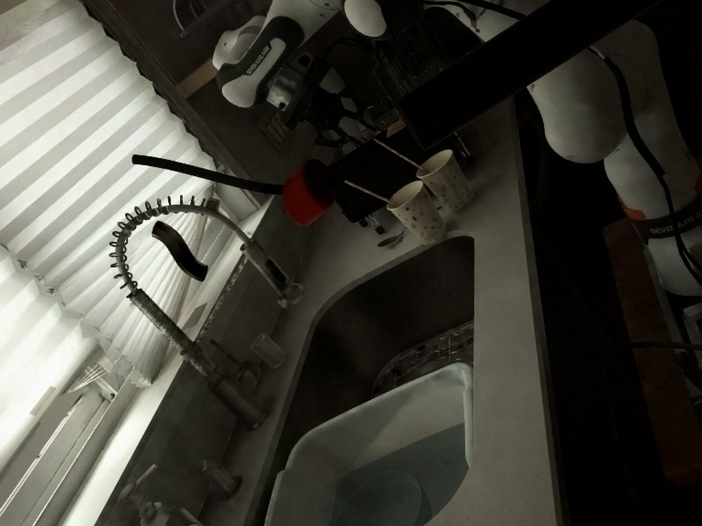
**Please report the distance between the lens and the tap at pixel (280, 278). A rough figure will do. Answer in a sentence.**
I'd say 1.1 metres.

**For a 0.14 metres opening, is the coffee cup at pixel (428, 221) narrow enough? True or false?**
true

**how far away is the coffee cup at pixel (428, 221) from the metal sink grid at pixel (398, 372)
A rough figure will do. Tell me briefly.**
0.4 metres

